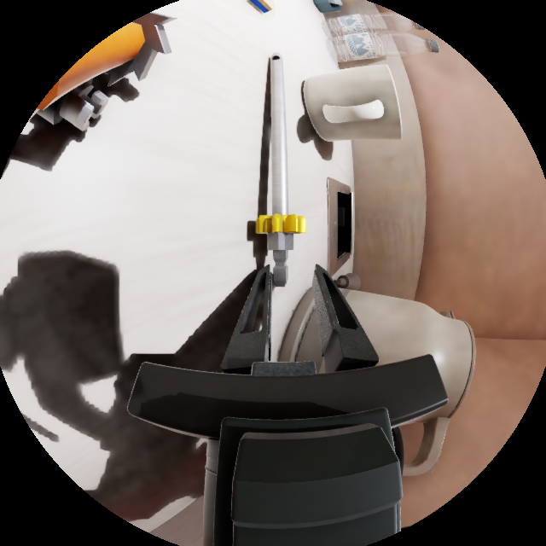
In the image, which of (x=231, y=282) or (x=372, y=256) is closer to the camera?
(x=231, y=282)

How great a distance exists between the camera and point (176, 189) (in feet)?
0.239

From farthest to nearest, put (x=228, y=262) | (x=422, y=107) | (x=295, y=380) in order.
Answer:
1. (x=422, y=107)
2. (x=228, y=262)
3. (x=295, y=380)

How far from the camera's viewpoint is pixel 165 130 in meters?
0.060

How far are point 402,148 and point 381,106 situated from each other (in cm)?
24.5

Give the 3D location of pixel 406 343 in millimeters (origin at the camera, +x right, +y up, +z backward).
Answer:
(104, -55, -124)

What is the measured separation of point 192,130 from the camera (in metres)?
0.071

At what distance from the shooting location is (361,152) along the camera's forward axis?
1.046 feet

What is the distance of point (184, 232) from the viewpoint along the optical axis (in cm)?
8.1

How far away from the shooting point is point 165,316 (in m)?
0.078

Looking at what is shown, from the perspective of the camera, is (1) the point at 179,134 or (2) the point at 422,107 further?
(2) the point at 422,107

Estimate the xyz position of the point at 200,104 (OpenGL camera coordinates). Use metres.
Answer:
(-0.036, 0.084, -0.069)

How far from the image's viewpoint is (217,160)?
8.7 centimetres

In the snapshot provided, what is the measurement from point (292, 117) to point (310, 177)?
0.063 m

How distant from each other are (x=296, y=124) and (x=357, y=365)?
18.6 centimetres

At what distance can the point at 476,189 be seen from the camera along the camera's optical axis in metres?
0.216

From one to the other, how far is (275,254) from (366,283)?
351 millimetres

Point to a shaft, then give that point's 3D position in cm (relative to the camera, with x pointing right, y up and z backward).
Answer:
(280, 238), at (0.4, 1.9, -11.0)

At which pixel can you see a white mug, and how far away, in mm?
(340, 92), 122 mm
